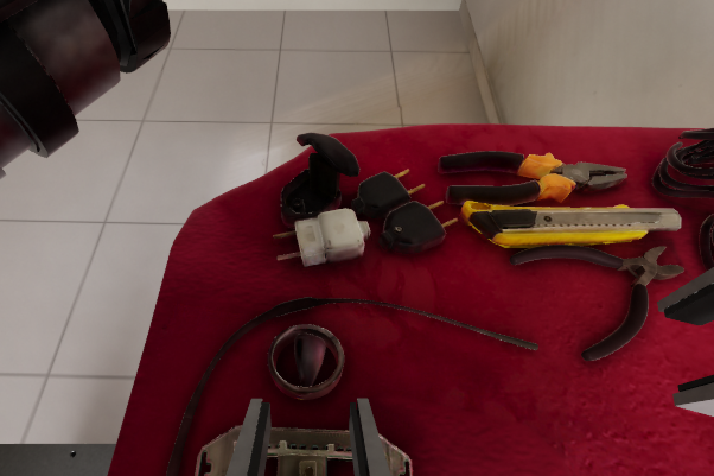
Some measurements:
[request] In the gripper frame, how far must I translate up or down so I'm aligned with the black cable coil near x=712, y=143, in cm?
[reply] 9.4cm up
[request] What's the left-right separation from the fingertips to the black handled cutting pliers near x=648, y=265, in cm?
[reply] 23.3cm right
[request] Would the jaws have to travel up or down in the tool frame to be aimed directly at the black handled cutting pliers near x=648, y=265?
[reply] Up
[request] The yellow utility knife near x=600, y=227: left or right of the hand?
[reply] Right
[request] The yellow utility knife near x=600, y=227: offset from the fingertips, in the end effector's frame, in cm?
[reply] 20.3cm right, 3.9cm up and 14.5cm forward
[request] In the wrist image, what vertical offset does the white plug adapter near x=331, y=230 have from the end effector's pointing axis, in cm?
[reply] 3.7cm up
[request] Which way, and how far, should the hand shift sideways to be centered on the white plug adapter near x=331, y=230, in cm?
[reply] 1.4cm right
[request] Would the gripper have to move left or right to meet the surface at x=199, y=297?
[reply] Left
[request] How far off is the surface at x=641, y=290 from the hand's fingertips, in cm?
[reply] About 24.8cm
